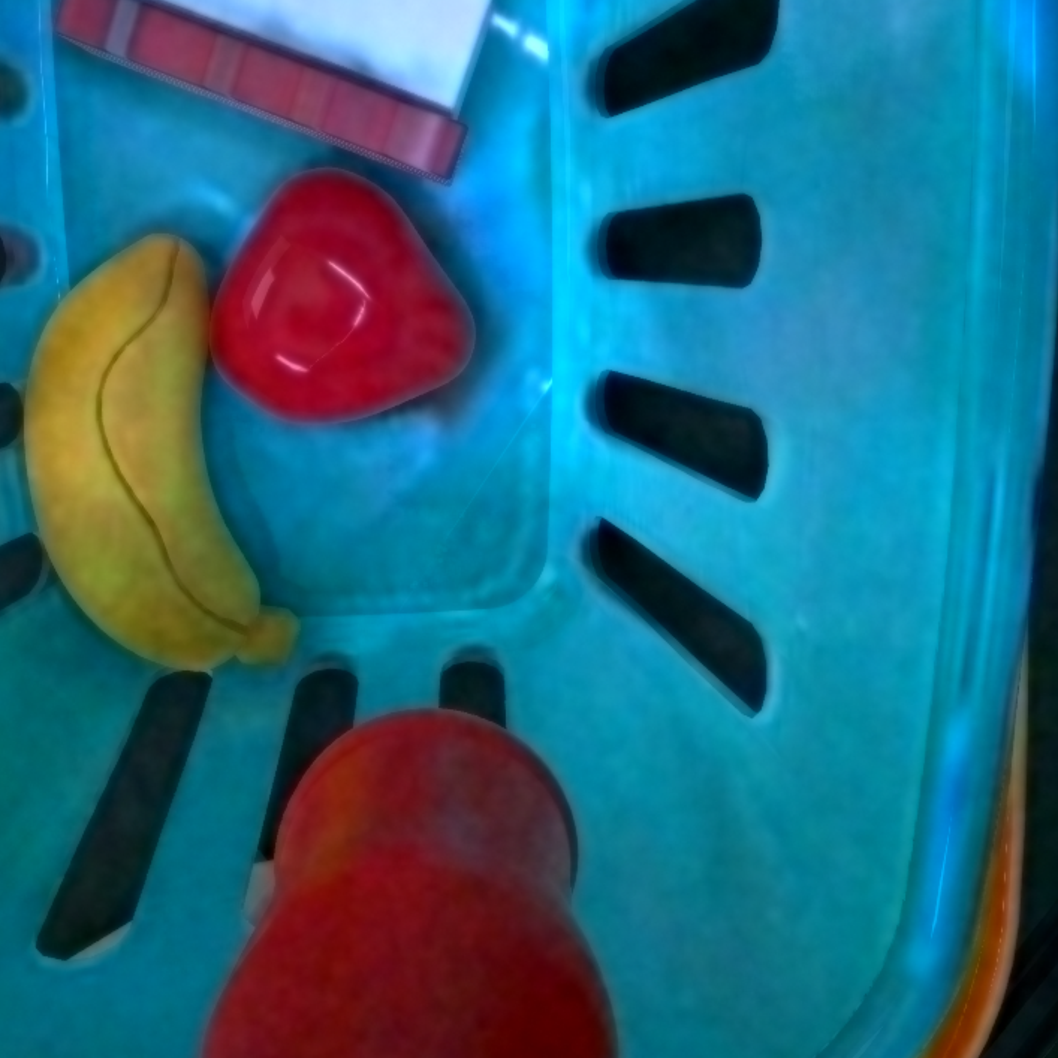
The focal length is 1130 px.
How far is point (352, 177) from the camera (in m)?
0.227
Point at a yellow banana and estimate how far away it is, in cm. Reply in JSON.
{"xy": [123, 389], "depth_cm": 21.2}
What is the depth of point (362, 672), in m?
0.245
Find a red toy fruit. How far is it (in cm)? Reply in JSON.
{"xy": [365, 338], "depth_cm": 22.1}
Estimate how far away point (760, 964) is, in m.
0.150
